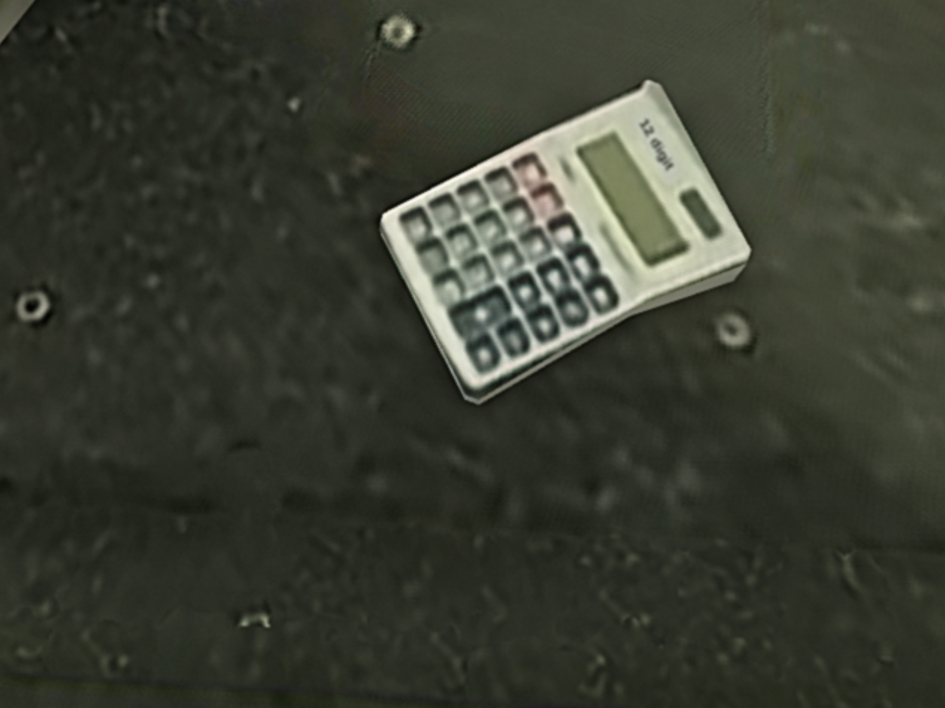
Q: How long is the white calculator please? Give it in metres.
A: Physically, the white calculator is about 0.134 m in length.
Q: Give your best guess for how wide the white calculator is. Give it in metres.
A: From the image, the width of the white calculator is estimated at 0.090 m.
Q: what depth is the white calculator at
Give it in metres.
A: The depth at the white calculator is 0.385 m.
